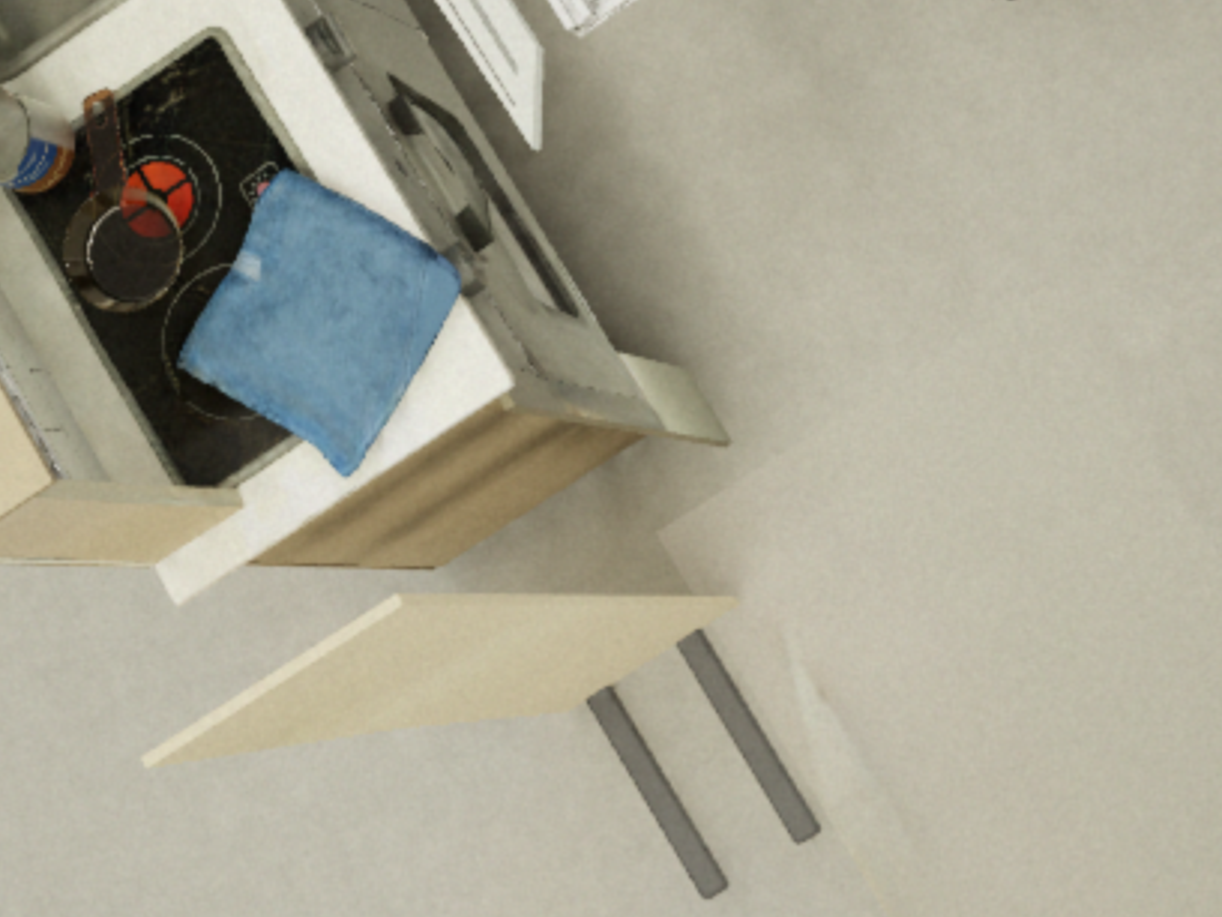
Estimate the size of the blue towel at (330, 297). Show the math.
Physical size: about 15.9 cm
Endpoints: (262, 415), (380, 213)
Size in pixels = sqrt((380 - 262)^2 + (415 - 213)^2) = 234 px
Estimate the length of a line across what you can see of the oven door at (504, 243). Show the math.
Physical size: about 34.0 cm
Endpoints: (360, 3), (591, 388)
Size in pixels = sqrt((591 - 360)^2 + (388 - 3)^2) = 449 px
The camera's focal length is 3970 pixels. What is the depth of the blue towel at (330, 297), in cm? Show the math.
Depth = focal length * physical size / size in pixels = 3970 * 15.9 / 234 = 269.8 cm
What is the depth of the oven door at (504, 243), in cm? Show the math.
Depth = focal length * physical size / size in pixels = 3970 * 34.0 / 449 = 300.6 cm
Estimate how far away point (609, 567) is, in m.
3.31
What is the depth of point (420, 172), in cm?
281.7
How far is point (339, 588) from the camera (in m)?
3.38
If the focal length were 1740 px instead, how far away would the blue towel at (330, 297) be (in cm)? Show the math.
Depth = focal length * physical size / size in pixels = 1740 * 15.9 / 234 = 118.2 cm
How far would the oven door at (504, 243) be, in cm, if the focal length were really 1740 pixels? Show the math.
Depth = focal length * physical size / size in pixels = 1740 * 34.0 / 449 = 131.8 cm
